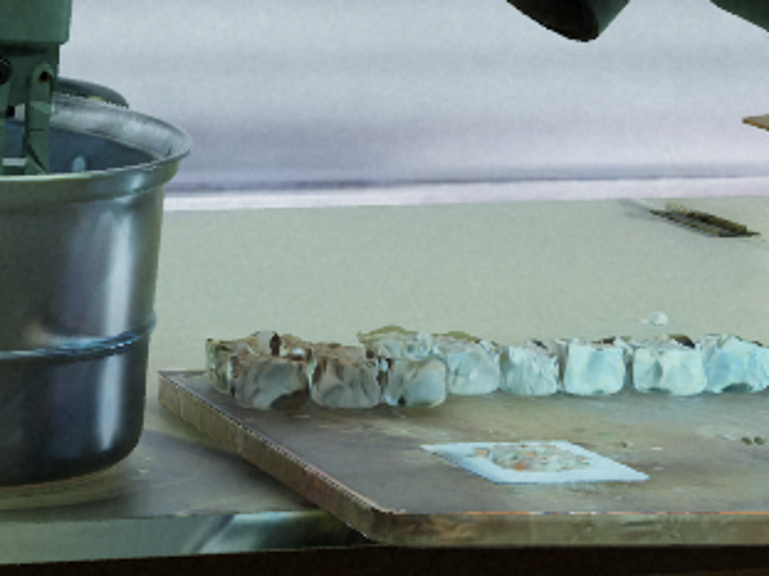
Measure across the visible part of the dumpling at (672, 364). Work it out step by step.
Physical size ≈ 3.5 cm
Endpoints: (625, 367), (701, 363)
Size in the image = √((701 - 625)² + (367 - 363)²) = 76 px
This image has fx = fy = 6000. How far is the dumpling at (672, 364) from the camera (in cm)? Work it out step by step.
Depth = focal length × physical size / size in the image = 6000 × 3.5 / 76 = 276.3 cm
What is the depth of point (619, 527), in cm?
250.3
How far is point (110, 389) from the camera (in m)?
2.555
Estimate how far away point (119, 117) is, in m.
2.668
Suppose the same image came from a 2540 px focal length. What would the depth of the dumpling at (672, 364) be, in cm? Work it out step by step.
Depth = focal length × physical size / size in the image = 2540 × 3.5 / 76 = 117.0 cm
